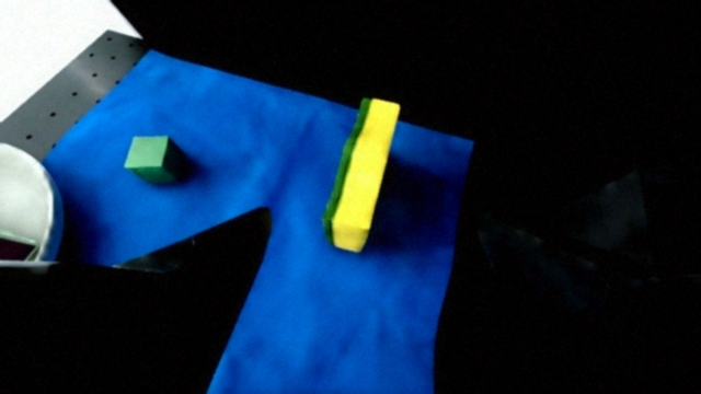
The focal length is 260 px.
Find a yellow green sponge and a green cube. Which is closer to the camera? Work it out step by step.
Yellow green sponge: pixel (354, 229), depth ≈ 15.9 cm
Green cube: pixel (152, 150), depth ≈ 21.9 cm
Depths: 15.9 < 21.9
Closer: yellow green sponge
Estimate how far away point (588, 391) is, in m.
0.066
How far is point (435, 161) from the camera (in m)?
0.262
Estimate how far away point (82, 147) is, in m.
0.252
